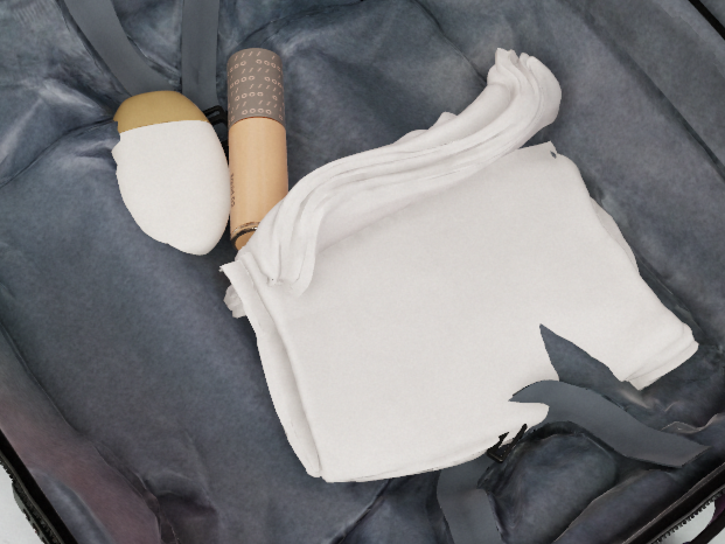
Operator: So how far away from us is the spot at (x=577, y=15) in this picture? Use inches. Number only.
Robot: 32.1
Operator: Find the depth of the white clothing at (x=409, y=277). Use inches. Number only.
Robot: 30.0
Operator: How far away from the viewer does the white bottle at (x=182, y=200) sit? Use inches. Number only.
Robot: 30.4
